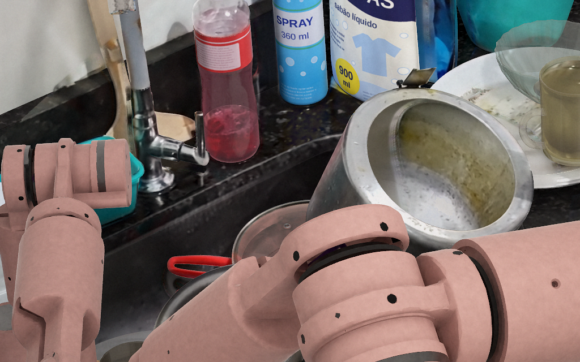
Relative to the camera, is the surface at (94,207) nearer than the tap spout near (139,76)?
Yep.
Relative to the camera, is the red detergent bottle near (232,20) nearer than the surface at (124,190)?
Nope.
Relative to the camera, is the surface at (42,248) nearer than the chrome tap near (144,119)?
Yep.
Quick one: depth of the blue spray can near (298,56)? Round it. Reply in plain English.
That's 2.5 m.
